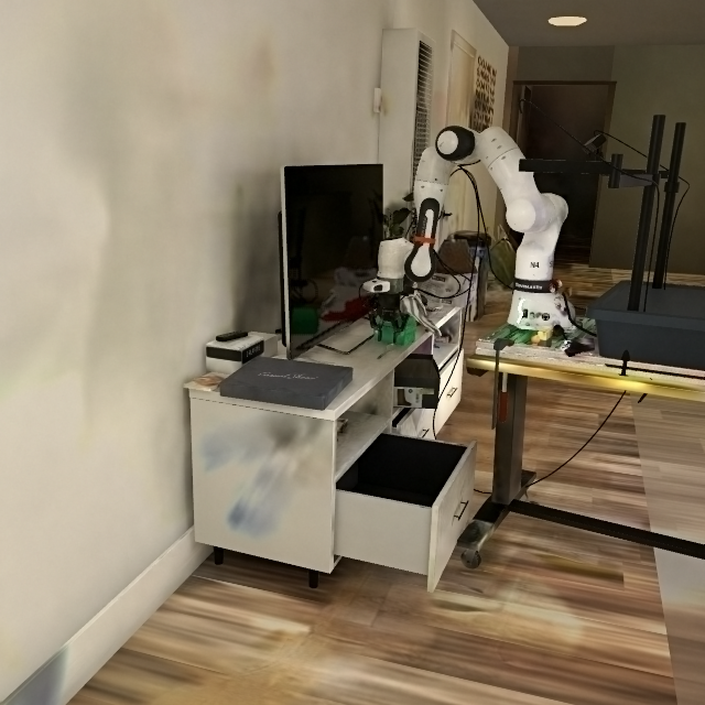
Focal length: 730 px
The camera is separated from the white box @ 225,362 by 7 feet.
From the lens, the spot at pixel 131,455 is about 6 feet away.
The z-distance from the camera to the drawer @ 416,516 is 6 feet.
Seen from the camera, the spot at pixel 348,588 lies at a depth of 7 feet.
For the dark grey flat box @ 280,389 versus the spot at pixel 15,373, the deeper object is the dark grey flat box @ 280,389.
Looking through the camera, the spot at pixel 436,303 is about 11 feet away.
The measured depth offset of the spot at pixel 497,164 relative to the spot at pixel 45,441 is 2 feet.
